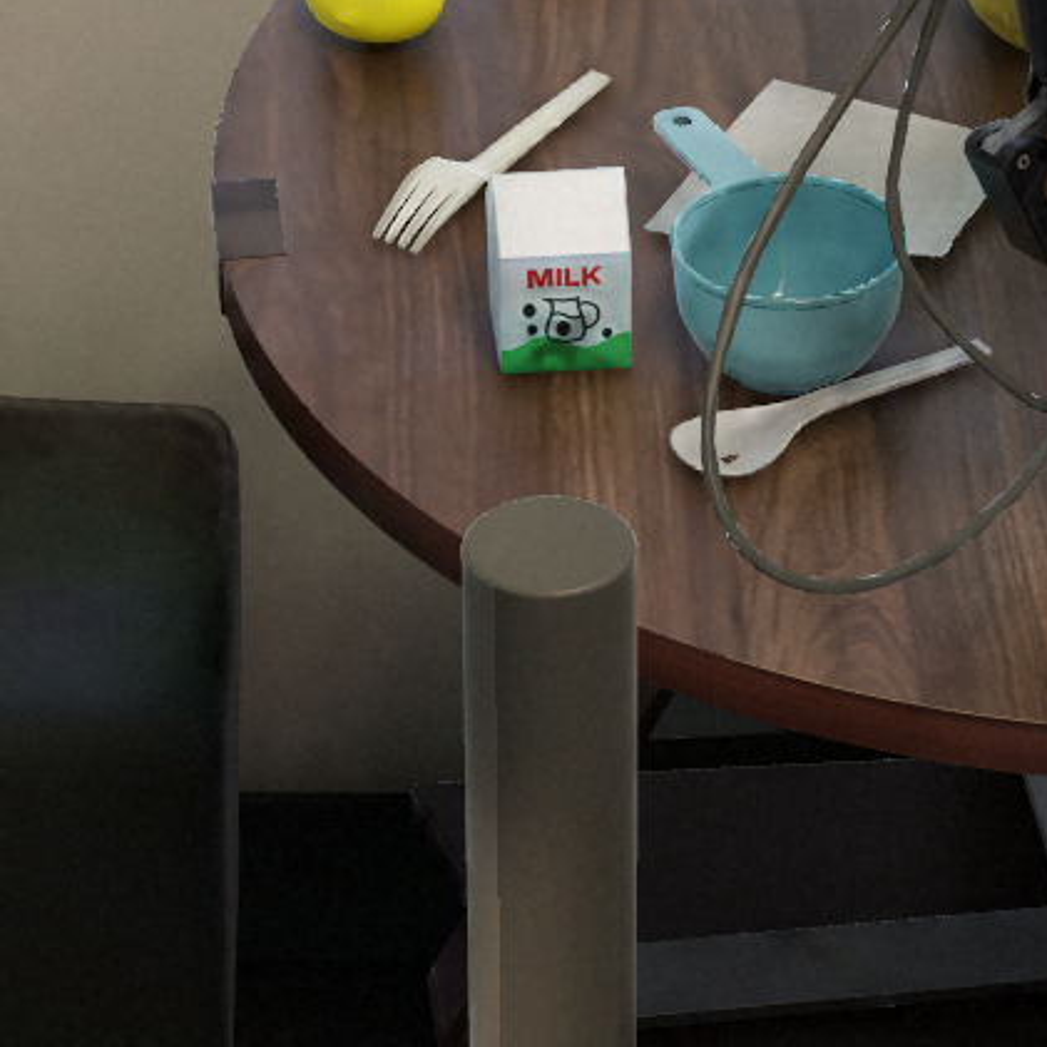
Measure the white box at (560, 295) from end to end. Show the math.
True size ≈ 7.9 cm
Edge pixels: (555, 171), (564, 370)
Size in pixels = sqrt((564 - 555)^2 + (370 - 171)^2) = 199 px
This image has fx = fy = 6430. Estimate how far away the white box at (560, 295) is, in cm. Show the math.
Distance = focal length * true size / size in pixels = 6430 * 7.9 / 199 = 255.3 cm
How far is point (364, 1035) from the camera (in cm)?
379.4
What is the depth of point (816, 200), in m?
2.512
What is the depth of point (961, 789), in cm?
296.2
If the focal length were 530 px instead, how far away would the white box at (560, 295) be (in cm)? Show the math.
Distance = focal length * true size / size in pixels = 530 * 7.9 / 199 = 21.0 cm
